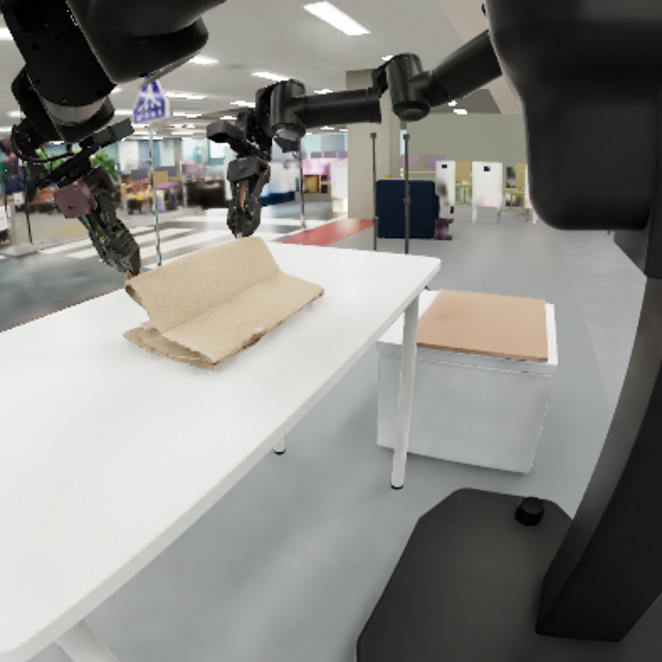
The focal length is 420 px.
pixel x=378, y=553 to the beige towel located at x=220, y=281 depth separation: 17 in
the white box located at x=451, y=424 z-depth: 56 in
closest to lens, the brown board located at x=469, y=326 or pixel x=545, y=541: pixel x=545, y=541
camera distance pixel x=288, y=101 minus pixel x=493, y=625: 6 in
pixel x=229, y=538 depth from viewpoint: 47 in
